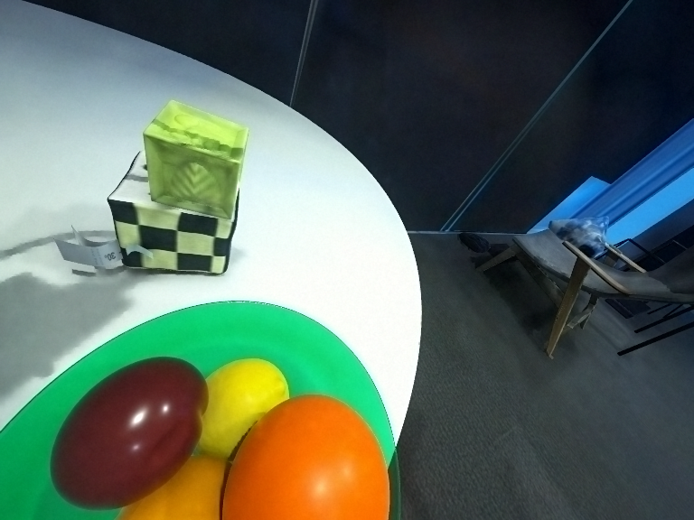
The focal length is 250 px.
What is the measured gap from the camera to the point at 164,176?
0.170 m

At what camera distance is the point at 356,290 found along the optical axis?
1.005 ft

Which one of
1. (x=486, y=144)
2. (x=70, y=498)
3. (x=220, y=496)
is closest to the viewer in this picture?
(x=70, y=498)

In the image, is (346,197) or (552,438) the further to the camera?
(552,438)

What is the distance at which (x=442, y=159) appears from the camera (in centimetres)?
150.5

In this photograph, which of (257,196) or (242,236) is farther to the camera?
(257,196)

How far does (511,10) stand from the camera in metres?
1.008

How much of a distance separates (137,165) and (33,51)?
0.446 meters

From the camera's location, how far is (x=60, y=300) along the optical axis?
18.5 centimetres

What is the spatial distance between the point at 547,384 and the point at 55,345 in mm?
1923

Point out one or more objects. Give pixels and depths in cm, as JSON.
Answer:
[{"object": "dark fruit", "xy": [157, 421], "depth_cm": 9.6}, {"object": "patterned toy block", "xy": [133, 208], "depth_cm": 17.6}, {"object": "armchair", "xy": [618, 288], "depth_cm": 129.7}, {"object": "light green toy block", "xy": [201, 179], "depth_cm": 17.3}]

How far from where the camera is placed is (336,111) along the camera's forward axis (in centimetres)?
104.3

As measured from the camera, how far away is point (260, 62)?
832 millimetres

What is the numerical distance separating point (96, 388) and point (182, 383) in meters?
0.030

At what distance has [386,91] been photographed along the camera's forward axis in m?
1.061

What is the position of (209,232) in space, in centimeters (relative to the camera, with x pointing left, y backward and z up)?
(11.3, -20.5, 2.3)

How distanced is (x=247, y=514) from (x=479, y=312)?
1.788 m

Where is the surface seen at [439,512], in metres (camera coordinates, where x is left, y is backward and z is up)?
(-0.301, -0.813, -0.822)
